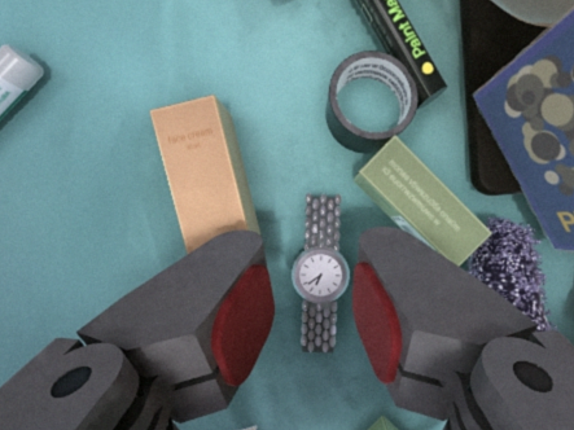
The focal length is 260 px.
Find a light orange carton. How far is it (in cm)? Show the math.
Pixel: (202, 165)
Opposite edges: (168, 181), (243, 162)
Span in pixels = √((243 - 168)² + (181 - 162)²) = 77 px
Real span ≈ 3.3 cm
Distance = focal length × real span / span in pixels = 260 × 3.3 / 77 = 11.1 cm
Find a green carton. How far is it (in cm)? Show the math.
Pixel: (455, 226)
Opposite edges: (373, 156), (471, 254)
Span in pixels = √((471 - 373)² + (254 - 156)²) = 139 px
Real span ≈ 5.7 cm
Distance = focal length × real span / span in pixels = 260 × 5.7 / 139 = 10.7 cm
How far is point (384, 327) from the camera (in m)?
0.067
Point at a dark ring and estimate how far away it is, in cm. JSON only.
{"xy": [364, 62], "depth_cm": 11.4}
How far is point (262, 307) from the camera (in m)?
0.086
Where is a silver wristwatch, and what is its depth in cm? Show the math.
Pixel: (323, 260)
Opposite edges: (320, 197), (320, 352)
Span in pixels = 352 - 197 = 155 px
Real span ≈ 7.4 cm
Distance = focal length × real span / span in pixels = 260 × 7.4 / 155 = 12.4 cm
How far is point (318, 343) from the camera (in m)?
0.123
